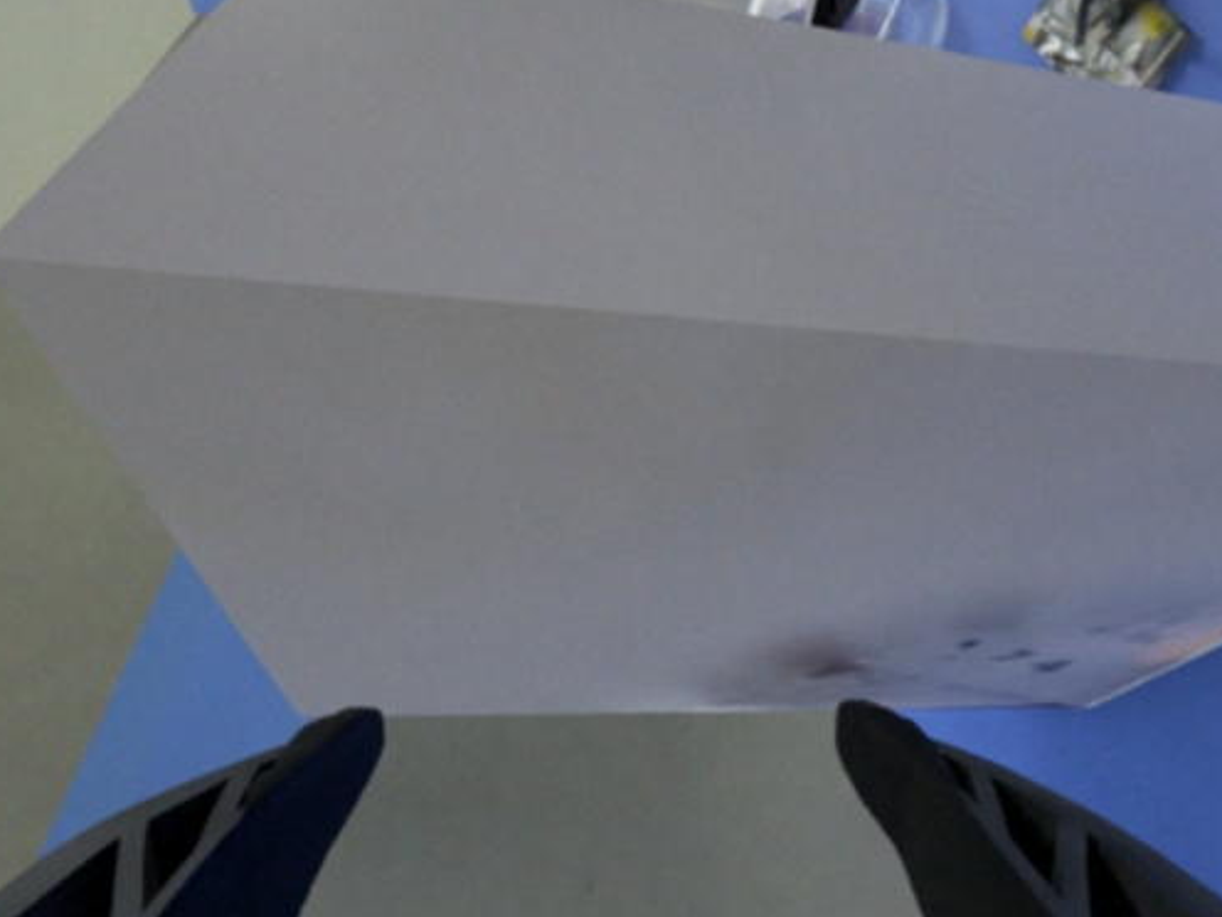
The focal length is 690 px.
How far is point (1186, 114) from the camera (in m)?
0.182
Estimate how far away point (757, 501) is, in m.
0.138
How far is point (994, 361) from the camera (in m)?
0.110
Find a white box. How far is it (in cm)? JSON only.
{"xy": [713, 380], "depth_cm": 10.9}
